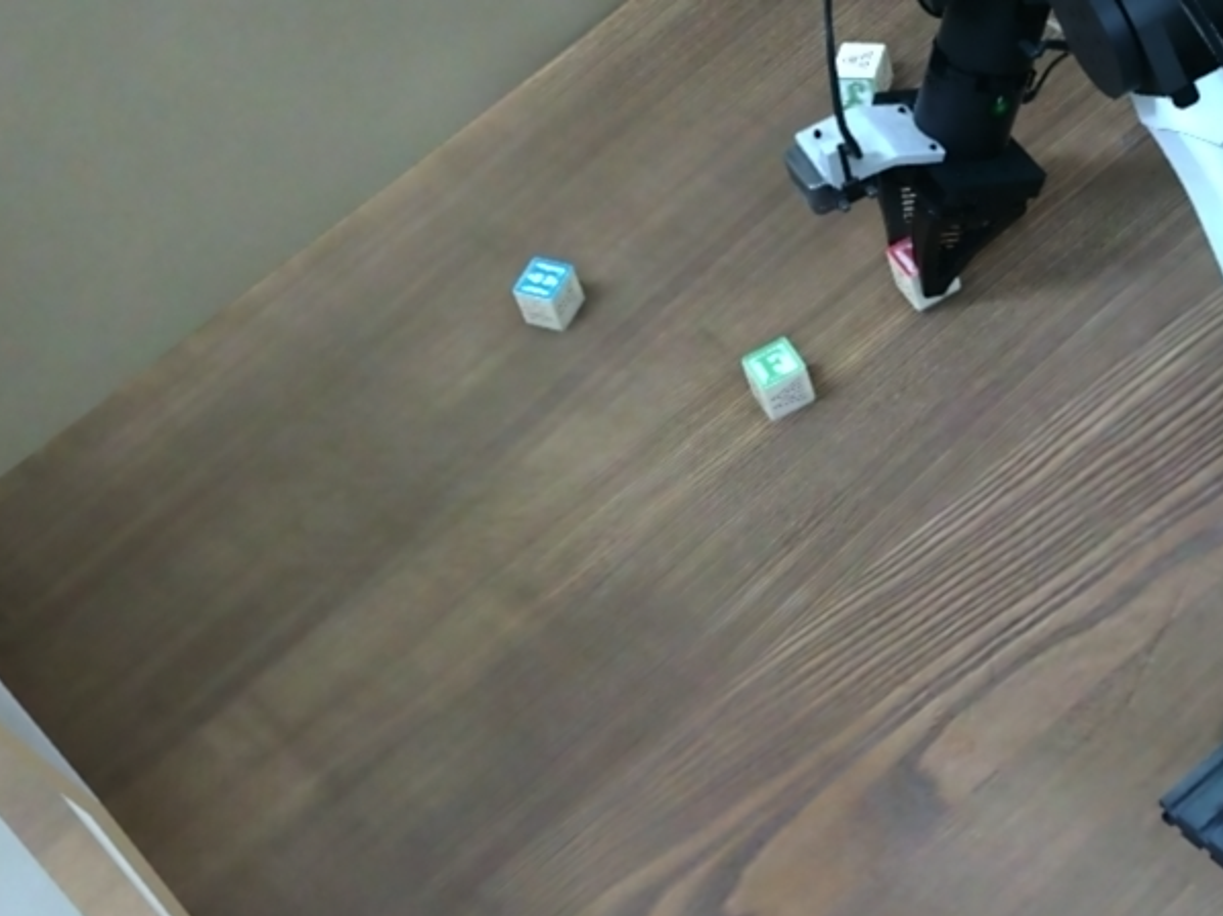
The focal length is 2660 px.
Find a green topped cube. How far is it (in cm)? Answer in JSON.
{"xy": [786, 379], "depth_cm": 157.8}
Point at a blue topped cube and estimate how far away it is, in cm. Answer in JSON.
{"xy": [559, 293], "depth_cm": 167.9}
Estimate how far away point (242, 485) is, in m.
1.701
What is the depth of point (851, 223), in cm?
167.7
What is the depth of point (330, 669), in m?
1.589
